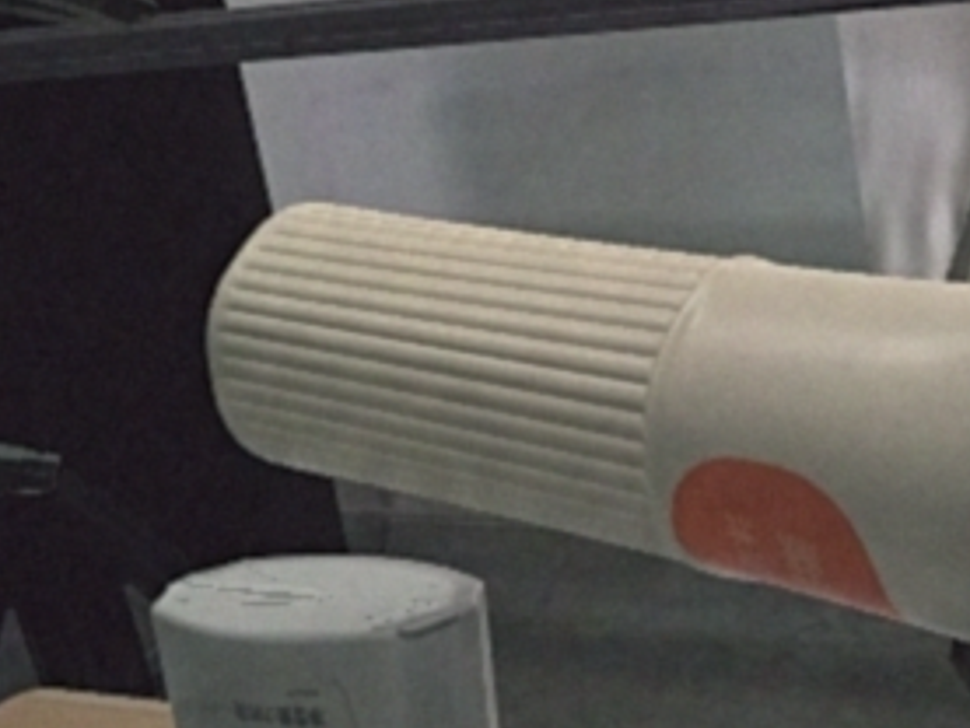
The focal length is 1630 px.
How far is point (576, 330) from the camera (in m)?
0.268
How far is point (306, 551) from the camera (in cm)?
184.2
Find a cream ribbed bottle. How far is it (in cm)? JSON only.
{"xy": [968, 467], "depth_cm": 22.0}
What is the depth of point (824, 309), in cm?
24.5
